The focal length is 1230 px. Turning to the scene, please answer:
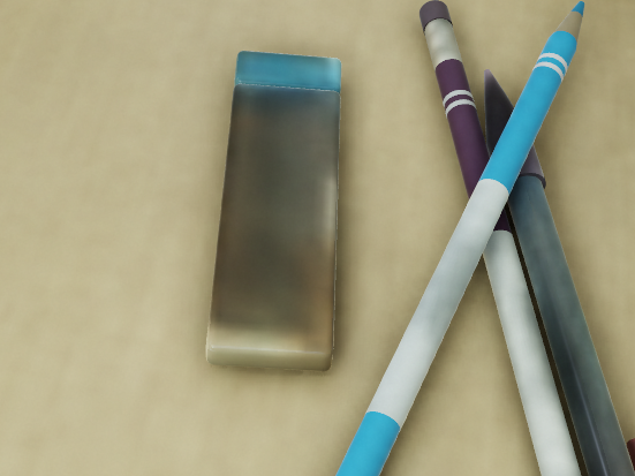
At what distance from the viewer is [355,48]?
0.955 ft

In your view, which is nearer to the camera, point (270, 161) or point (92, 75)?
point (270, 161)

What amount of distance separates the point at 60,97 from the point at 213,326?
7.5 cm

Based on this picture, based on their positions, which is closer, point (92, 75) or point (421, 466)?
point (421, 466)

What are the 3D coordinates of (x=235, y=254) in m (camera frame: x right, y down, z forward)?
(-0.016, 0.003, 0.241)

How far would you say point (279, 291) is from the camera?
0.24m

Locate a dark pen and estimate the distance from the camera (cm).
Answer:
(546,264), 24.3 cm

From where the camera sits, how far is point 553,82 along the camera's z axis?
265 mm

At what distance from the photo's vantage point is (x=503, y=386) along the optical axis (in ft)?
0.77

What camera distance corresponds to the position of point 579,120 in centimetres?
28.2

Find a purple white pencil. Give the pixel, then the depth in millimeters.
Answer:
(552,436), 221 millimeters

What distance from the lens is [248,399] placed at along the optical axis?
0.752 feet

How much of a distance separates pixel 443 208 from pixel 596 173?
0.04 m

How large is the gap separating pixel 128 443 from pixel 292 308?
3.9 cm

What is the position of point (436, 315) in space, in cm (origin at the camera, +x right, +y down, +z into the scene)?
(2.2, 1.4, 22.8)

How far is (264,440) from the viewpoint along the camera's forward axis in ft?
0.73

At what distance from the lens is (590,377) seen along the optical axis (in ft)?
0.74

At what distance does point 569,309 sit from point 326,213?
0.05 meters

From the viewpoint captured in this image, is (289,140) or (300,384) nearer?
(300,384)
